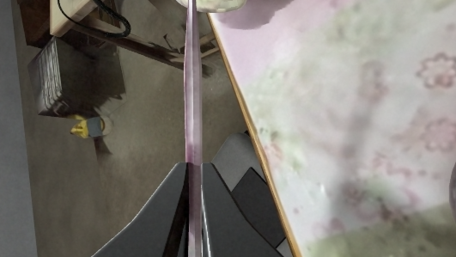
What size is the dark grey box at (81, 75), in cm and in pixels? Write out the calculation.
True size ≈ 47.4 cm
Opposite edges: (31, 85), (120, 68)
Size in pixels = √((120 - 31)² + (85 - 68)²) = 91 px
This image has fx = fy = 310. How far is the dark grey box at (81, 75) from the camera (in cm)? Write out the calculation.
Depth = focal length × true size / size in pixels = 310 × 47.4 / 91 = 161.5 cm
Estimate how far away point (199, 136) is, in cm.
8.3
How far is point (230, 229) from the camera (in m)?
0.050
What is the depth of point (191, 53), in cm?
7.5
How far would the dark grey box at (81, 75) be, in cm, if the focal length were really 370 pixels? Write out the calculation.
Depth = focal length × true size / size in pixels = 370 × 47.4 / 91 = 192.7 cm
